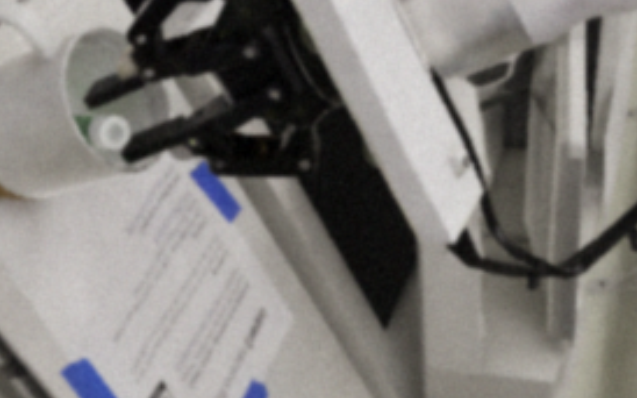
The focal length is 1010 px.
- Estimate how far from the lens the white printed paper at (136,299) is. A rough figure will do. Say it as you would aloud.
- seventy-three centimetres
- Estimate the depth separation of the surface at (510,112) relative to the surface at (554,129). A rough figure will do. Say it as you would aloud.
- twenty-nine centimetres
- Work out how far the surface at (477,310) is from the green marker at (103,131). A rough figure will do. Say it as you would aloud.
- forty-six centimetres
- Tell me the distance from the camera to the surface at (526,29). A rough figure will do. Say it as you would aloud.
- forty-six centimetres
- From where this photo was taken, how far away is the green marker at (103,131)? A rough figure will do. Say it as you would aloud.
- fifty-four centimetres
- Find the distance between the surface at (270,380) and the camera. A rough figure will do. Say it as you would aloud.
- eighty-five centimetres
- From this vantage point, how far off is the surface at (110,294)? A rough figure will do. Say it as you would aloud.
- seventy-one centimetres
